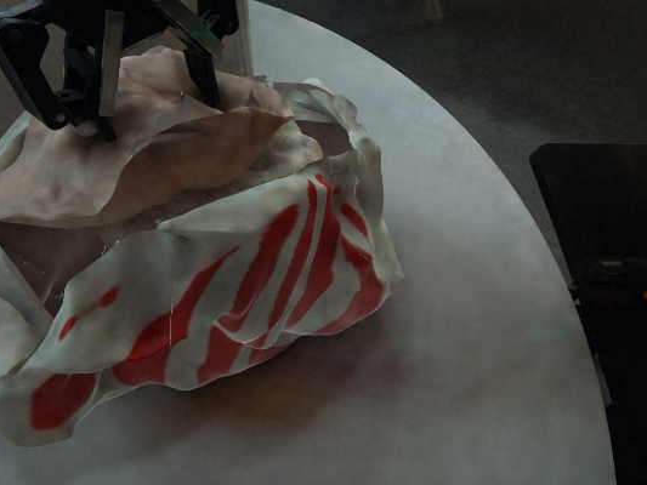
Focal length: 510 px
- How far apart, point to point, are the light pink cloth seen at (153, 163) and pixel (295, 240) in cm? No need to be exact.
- ~9 cm
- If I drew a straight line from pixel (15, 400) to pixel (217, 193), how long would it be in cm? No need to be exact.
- ~17 cm
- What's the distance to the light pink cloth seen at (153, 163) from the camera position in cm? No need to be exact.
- ~27 cm
